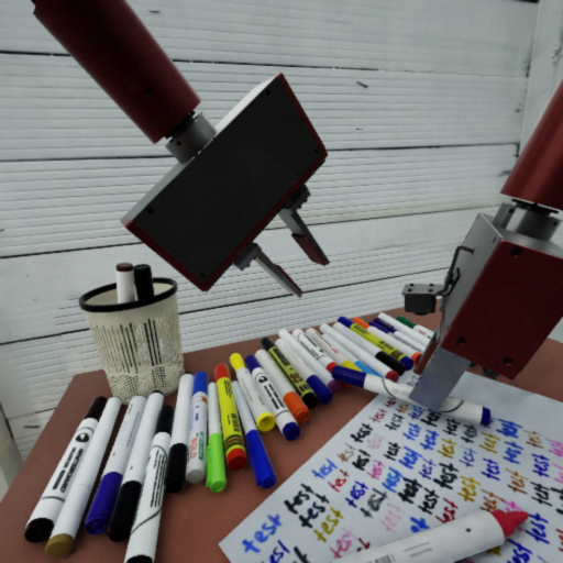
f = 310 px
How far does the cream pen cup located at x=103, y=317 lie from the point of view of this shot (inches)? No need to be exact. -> 12
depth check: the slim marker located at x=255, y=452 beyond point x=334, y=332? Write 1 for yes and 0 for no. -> 0
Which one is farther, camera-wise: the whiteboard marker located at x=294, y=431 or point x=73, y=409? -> point x=73, y=409
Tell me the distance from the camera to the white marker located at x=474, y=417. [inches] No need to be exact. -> 11
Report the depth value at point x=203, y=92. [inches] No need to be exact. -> 22
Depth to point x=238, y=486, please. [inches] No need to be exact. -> 9
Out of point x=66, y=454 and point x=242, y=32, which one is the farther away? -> point x=242, y=32
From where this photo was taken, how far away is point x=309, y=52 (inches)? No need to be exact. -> 23
